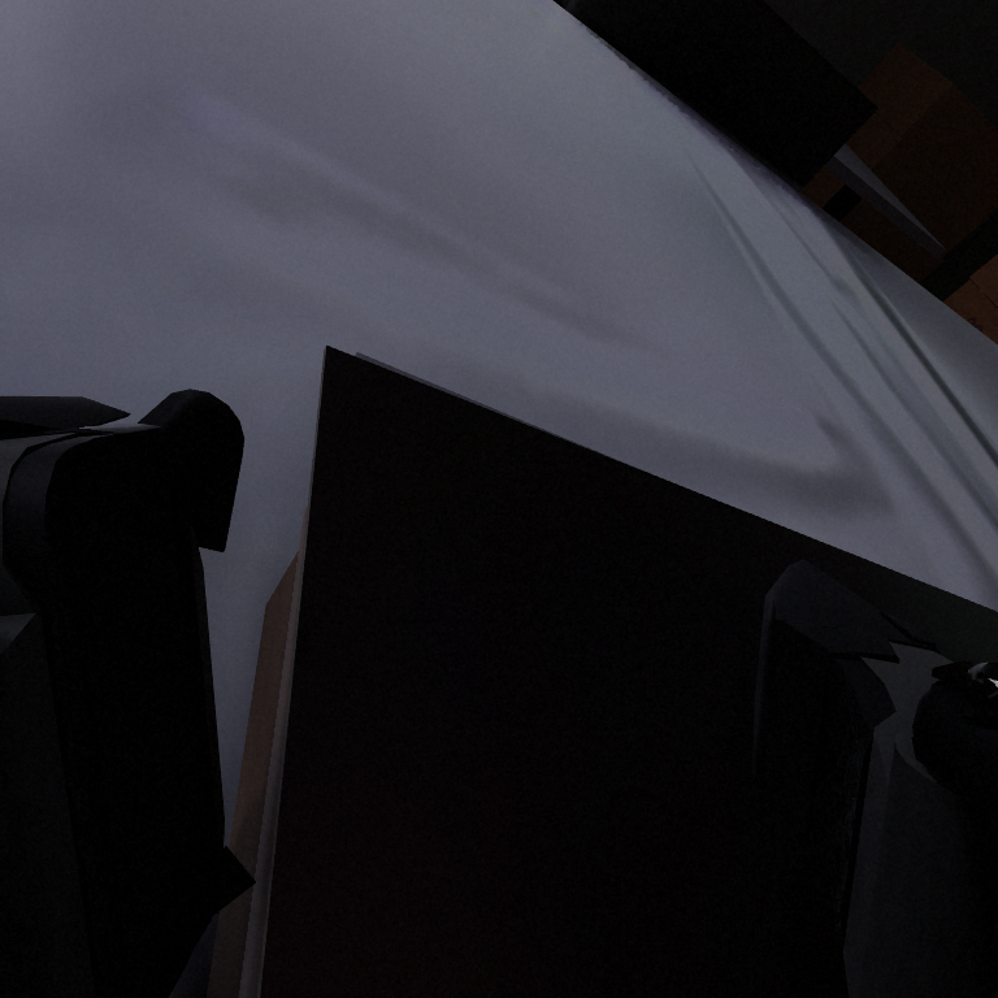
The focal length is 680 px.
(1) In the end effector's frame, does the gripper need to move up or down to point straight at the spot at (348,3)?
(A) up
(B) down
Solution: (A)
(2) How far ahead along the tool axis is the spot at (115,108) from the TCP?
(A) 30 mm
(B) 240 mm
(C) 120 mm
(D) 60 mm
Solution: (C)
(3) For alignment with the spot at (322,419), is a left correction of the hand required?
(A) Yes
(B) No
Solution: (A)
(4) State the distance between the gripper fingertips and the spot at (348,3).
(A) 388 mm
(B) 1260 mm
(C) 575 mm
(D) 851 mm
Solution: (A)
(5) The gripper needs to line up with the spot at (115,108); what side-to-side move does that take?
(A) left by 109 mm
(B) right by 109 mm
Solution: (A)
